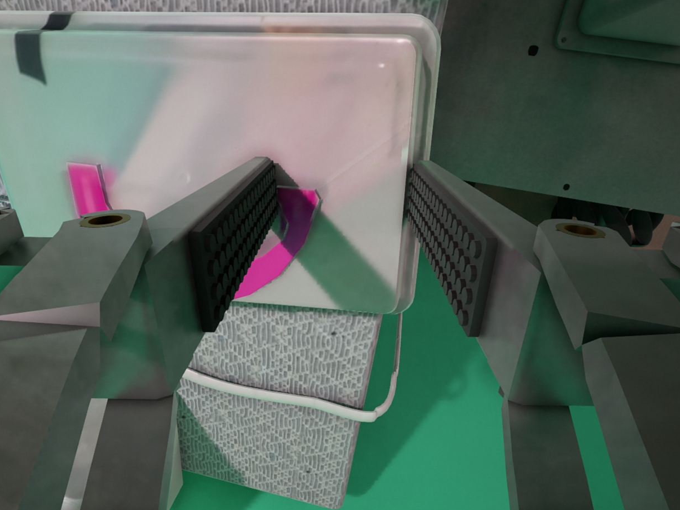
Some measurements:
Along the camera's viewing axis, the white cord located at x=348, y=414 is 207 millimetres out.
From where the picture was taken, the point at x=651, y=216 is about 691 millimetres away.
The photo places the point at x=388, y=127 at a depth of 119 millimetres.
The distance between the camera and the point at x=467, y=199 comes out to 82 millimetres.
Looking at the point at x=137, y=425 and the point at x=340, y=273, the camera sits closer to the point at x=137, y=425.
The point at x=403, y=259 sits 147 millimetres from the camera.
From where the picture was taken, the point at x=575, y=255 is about 42 millimetres away.
